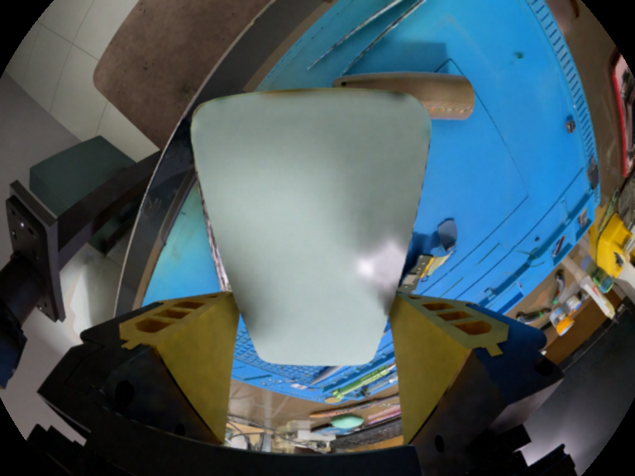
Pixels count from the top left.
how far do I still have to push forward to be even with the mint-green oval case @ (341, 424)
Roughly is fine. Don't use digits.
Twelve centimetres
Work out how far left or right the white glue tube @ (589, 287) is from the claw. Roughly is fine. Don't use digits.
Right by forty-three centimetres
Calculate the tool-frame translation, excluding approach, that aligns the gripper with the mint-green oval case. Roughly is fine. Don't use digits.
Right by five centimetres / down by thirty-seven centimetres
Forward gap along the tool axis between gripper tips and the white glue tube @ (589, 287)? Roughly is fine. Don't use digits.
Eight centimetres
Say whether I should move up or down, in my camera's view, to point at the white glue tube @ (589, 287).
Down
